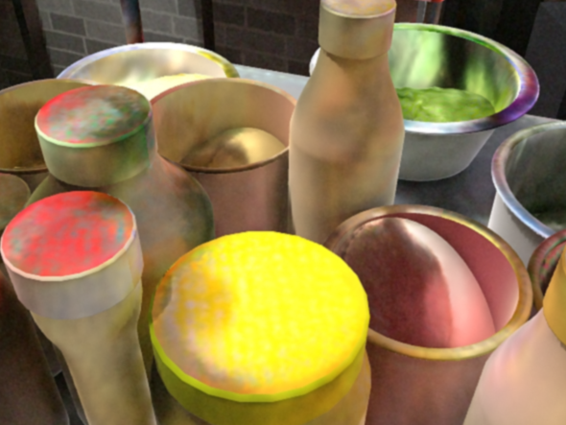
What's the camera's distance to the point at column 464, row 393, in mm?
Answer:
Its depth is about 300 mm.
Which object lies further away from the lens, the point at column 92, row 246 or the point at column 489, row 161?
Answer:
Probably the point at column 489, row 161.
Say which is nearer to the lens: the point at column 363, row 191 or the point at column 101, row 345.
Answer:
Pretty sure it's the point at column 101, row 345.
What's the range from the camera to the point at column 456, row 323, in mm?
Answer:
Close to 336 mm.
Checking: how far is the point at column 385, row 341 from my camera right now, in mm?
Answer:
273 mm.
